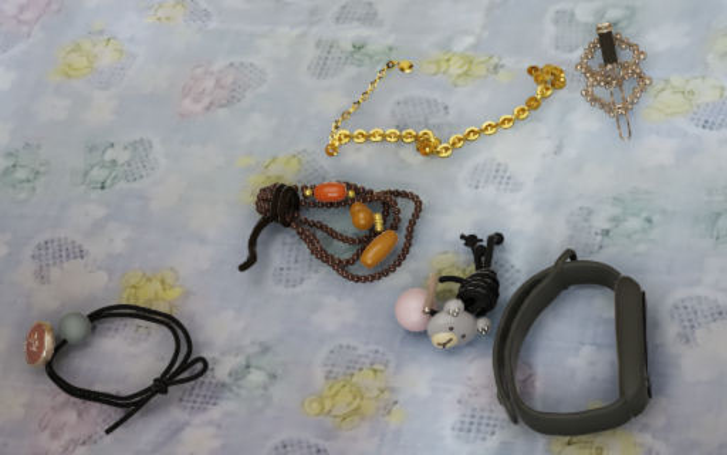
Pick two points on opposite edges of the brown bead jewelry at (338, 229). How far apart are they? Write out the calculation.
Real size ≈ 6.0 cm
Opposite edges: (257, 222), (412, 237)
Size in pixels = √((412 - 257)² + (237 - 222)²) = 156 px
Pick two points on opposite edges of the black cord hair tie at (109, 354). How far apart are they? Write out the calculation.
Real size ≈ 5.0 cm
Opposite edges: (58, 386), (172, 315)
Size in pixels = √((172 - 58)² + (386 - 315)²) = 134 px
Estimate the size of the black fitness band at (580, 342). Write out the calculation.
Real size ≈ 5.5 cm
Opposite edges: (494, 342), (649, 342)
Size in pixels = 649 - 494 = 155 px
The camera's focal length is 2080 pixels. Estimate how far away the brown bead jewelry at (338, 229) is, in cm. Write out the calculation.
Depth = focal length · real size / size in pixels = 2080 · 6.0 / 156 = 80.0 cm
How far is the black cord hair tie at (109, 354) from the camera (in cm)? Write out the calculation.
Depth = focal length · real size / size in pixels = 2080 · 5.0 / 134 = 77.6 cm
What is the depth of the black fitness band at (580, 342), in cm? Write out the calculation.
Depth = focal length · real size / size in pixels = 2080 · 5.5 / 155 = 73.8 cm
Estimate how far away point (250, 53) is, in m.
0.86
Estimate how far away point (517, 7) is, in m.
0.85
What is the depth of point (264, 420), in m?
0.76
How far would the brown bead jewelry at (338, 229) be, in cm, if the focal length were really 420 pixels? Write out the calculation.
Depth = focal length · real size / size in pixels = 420 · 6.0 / 156 = 16.2 cm
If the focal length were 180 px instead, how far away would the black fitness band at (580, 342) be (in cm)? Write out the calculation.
Depth = focal length · real size / size in pixels = 180 · 5.5 / 155 = 6.4 cm
